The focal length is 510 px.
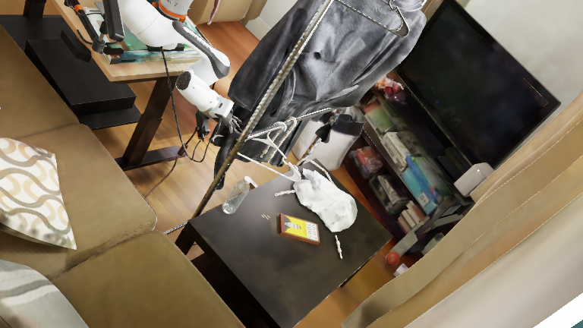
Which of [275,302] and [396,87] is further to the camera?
[396,87]

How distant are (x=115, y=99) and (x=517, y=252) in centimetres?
216.2

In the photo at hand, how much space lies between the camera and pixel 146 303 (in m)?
1.669

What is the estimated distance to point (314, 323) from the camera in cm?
253.7

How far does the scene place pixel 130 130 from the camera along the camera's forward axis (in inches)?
110.85

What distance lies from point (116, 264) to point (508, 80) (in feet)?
7.611

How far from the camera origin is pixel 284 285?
200.4 cm

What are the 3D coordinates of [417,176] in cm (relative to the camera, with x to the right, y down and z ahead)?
(78.6, 7.8, 318.7)

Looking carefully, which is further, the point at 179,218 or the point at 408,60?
the point at 408,60

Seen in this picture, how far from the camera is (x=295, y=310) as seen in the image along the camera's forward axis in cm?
194.8

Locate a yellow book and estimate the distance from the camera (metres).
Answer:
(310, 230), 2.258 metres

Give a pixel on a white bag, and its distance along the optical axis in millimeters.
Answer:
(344,212), 2369 millimeters

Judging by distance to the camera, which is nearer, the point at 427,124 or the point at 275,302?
the point at 275,302

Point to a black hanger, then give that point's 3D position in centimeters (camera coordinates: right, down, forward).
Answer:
[404,29], at (36.0, -42.8, 163.6)

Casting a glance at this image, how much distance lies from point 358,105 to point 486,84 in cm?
83.8

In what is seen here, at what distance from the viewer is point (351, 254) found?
2.312 m

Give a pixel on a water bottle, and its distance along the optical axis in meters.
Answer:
(228,203), 2.069 meters

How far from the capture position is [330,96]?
1937 millimetres

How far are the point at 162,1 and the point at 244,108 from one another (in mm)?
541

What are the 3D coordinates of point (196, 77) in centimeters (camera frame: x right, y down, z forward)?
(-32.6, -29.5, 175.5)

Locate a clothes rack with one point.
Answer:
(248, 134)

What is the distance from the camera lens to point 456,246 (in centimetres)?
134.1
